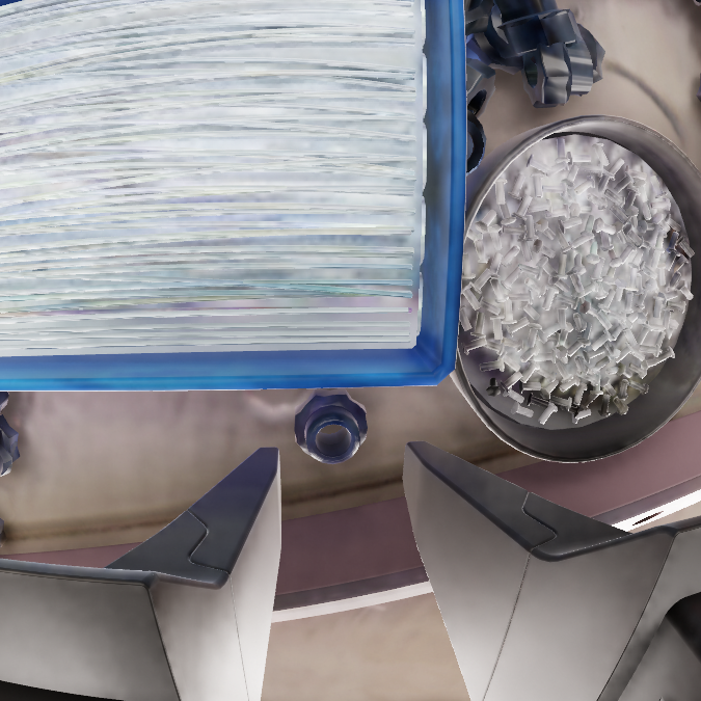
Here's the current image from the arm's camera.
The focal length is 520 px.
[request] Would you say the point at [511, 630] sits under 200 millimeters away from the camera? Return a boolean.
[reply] True
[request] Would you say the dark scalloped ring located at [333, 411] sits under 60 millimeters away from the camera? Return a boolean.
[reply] False
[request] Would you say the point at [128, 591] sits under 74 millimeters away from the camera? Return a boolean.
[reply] True
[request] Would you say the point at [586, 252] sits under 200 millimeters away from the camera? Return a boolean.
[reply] True
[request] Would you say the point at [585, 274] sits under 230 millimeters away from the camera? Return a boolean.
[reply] True
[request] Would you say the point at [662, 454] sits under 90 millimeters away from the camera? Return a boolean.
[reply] False
